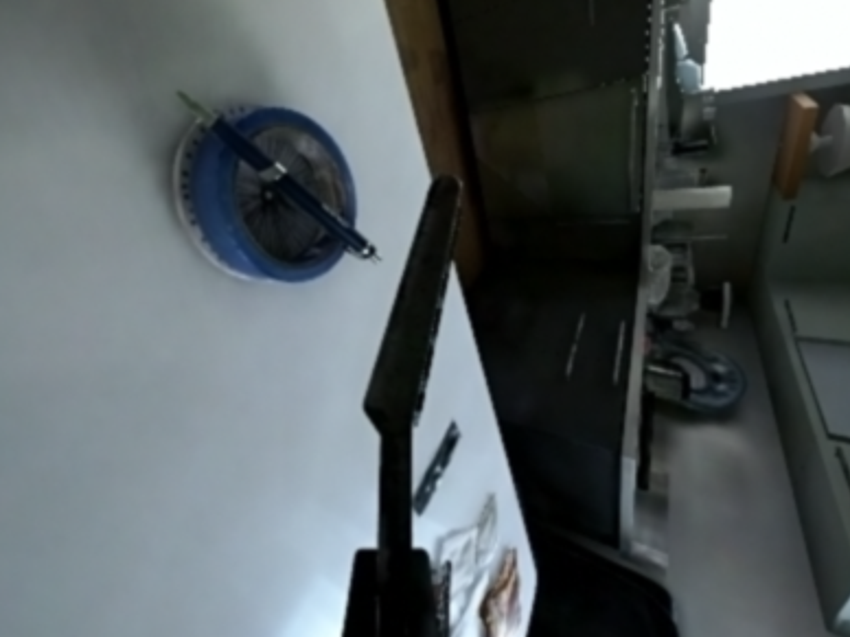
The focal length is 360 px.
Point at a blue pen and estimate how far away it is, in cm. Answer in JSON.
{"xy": [261, 160], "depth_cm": 17.4}
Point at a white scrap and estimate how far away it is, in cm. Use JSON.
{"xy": [458, 631], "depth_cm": 48.3}
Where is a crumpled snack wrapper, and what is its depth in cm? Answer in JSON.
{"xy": [507, 589], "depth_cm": 60.7}
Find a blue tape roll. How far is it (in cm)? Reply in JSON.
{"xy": [239, 255], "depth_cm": 18.0}
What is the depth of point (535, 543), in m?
1.128
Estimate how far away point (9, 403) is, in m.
0.139
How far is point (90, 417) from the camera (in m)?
0.159
